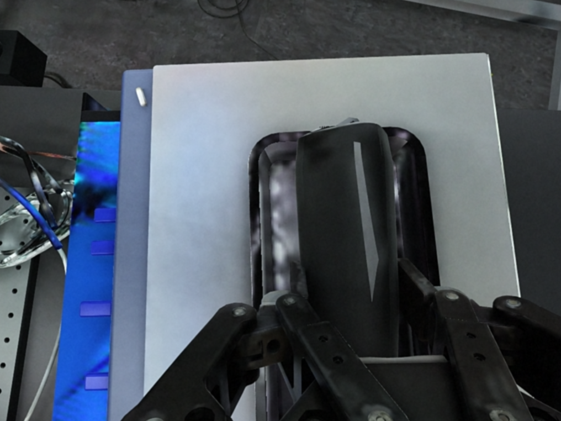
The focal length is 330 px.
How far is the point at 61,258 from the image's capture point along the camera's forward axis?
37.0 cm

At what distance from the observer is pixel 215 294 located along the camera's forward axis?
234 millimetres

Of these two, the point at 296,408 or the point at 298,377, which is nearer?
the point at 296,408

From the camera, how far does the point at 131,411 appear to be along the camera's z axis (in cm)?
7.5

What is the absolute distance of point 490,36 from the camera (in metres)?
1.214

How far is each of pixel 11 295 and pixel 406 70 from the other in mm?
449

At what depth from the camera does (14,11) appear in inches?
49.95

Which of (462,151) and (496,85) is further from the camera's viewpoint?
(496,85)

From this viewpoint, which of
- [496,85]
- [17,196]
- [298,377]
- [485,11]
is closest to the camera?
[298,377]

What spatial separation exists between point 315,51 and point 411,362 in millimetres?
1298

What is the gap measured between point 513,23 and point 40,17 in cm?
180.1

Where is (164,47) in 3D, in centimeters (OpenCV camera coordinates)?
(-43.9, -61.4, 123.2)

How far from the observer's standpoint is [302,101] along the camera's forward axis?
25.5 centimetres

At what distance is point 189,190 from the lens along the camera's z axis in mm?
246

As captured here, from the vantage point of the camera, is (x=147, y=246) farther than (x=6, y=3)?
No

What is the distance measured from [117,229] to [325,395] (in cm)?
22.0

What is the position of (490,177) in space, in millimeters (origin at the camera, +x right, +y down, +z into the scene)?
(156, -24, 243)

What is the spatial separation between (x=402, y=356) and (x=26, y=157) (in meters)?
0.358

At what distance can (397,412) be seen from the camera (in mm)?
69

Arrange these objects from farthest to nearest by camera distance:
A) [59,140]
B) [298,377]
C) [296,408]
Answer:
[59,140] → [298,377] → [296,408]

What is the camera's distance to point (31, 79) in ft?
1.412

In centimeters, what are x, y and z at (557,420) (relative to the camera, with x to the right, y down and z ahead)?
(6.2, 4.7, 7.3)

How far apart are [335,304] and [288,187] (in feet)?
0.387
